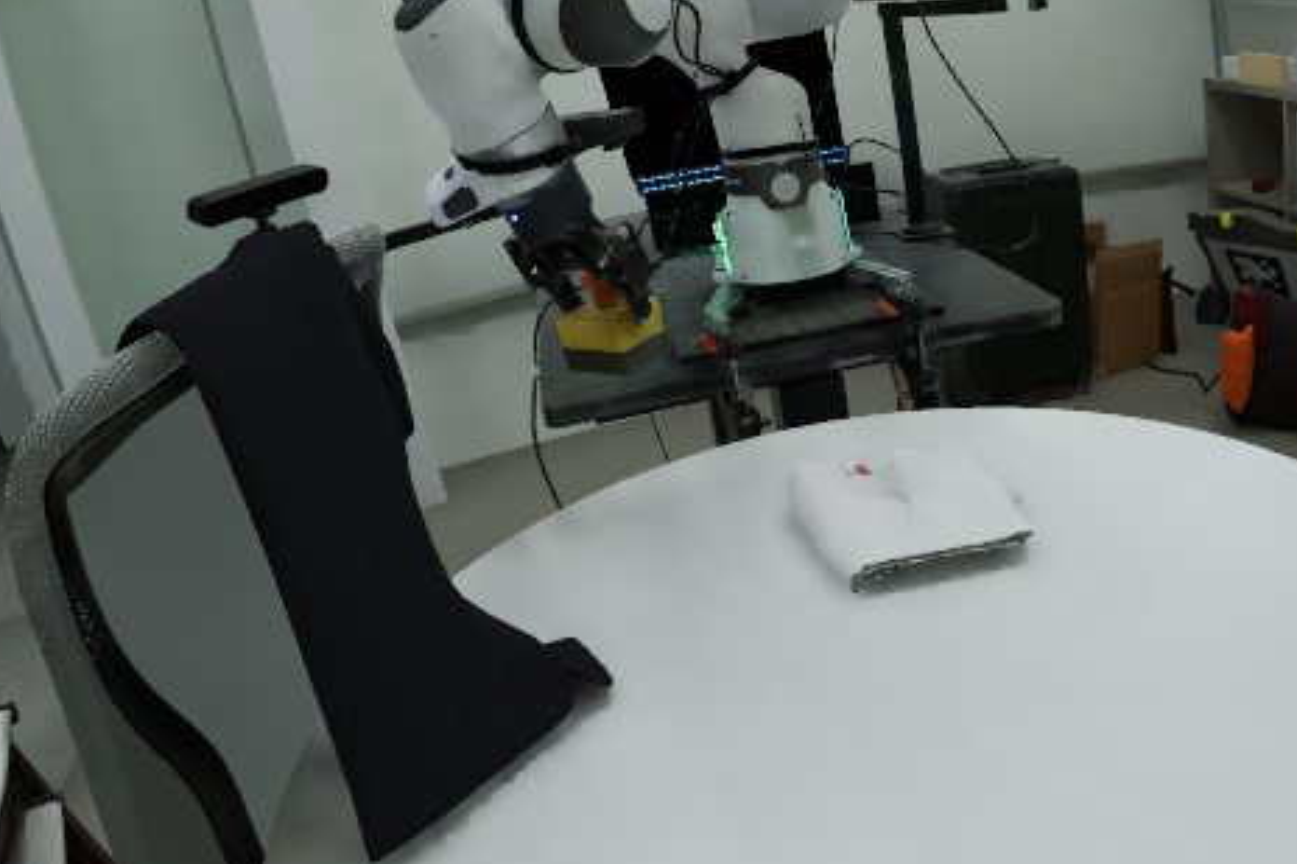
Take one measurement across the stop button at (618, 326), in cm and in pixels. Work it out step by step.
Physical size ≈ 10.2 cm
Endpoints: (556, 320), (667, 332)
Apparent size = √((667 − 556)² + (332 − 320)²) = 112 px
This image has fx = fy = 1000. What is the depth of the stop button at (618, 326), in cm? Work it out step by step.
Depth = focal length × physical size ÷ apparent size = 1000 × 10.2 ÷ 112 = 91.1 cm
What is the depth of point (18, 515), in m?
0.45
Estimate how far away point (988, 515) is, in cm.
74.5
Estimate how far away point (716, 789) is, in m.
0.59
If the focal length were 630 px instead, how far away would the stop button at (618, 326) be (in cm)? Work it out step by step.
Depth = focal length × physical size ÷ apparent size = 630 × 10.2 ÷ 112 = 57.4 cm
